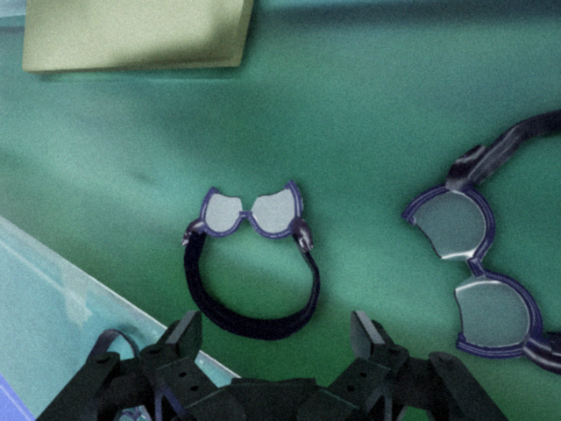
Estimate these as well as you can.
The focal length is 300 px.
What's the z-distance of pixel [416, 167] from the camera, in centimeters? Write numbers in words.
Answer: twenty-four centimetres
depth check: pixel [134, 126] vs pixel [450, 416], which is farther
Answer: pixel [134, 126]
What distance separates pixel [70, 28] from the camera, in centimeters? Write numbers in words.
Answer: forty-three centimetres
How far does the camera sit from pixel [509, 151], in centimeters? Write numbers in words.
Answer: twenty centimetres
how far pixel [323, 27] from pixel [416, 167]
I need it in centimeters. Write numbers in words.
Answer: fifteen centimetres
camera to pixel [304, 205] distance pls
I need it in centimeters. Write numbers in words.
Answer: twenty-eight centimetres
Give me the range from the camera to pixel [323, 27]. I need it in centimeters. Write numbers in words.
Answer: twenty-seven centimetres
